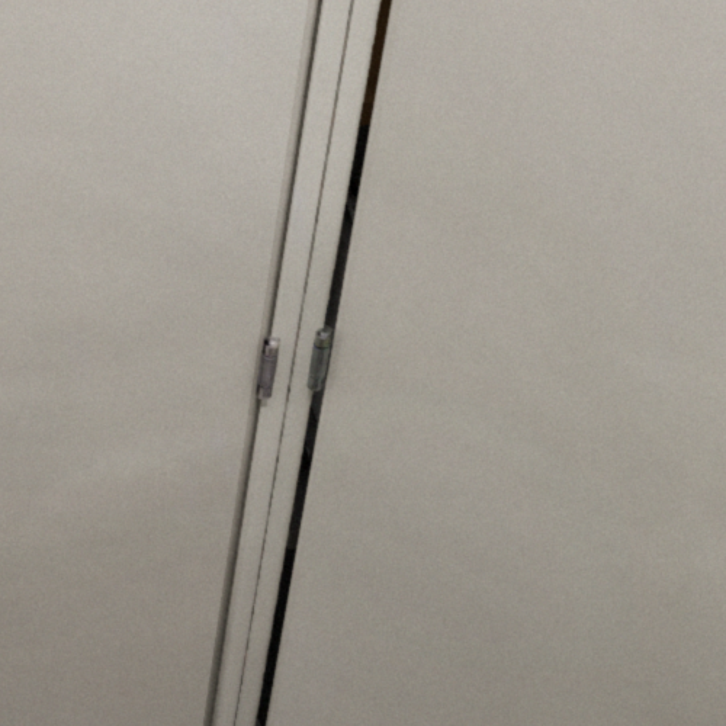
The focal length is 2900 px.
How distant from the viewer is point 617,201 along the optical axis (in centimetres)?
200.8

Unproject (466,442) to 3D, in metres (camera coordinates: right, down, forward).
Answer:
(0.080, 0.061, 2.238)

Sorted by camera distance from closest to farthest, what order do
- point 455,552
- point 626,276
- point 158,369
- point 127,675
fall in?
1. point 626,276
2. point 158,369
3. point 455,552
4. point 127,675

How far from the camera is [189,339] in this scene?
2.17 metres

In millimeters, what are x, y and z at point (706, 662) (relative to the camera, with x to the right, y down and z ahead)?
(273, 238, 2306)

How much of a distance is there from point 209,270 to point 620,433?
330 millimetres

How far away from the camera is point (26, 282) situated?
2.07m

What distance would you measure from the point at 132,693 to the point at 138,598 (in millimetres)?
136

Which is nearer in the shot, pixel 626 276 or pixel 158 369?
pixel 626 276

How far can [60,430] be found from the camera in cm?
220.9

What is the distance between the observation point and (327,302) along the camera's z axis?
7.179 ft

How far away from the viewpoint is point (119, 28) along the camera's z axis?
1.91 meters

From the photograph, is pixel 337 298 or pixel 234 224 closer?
pixel 234 224

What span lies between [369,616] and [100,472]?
298 millimetres

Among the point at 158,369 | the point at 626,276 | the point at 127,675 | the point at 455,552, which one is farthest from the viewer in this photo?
the point at 127,675

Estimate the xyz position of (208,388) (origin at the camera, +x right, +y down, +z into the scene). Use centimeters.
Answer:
(-11.8, 1.9, 222.4)

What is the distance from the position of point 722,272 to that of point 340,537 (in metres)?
0.49

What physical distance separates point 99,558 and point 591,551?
39.9 centimetres

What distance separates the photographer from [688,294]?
2042 millimetres

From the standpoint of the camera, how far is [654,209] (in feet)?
6.56

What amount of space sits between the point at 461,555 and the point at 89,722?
1.307ft

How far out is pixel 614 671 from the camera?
235.7 centimetres
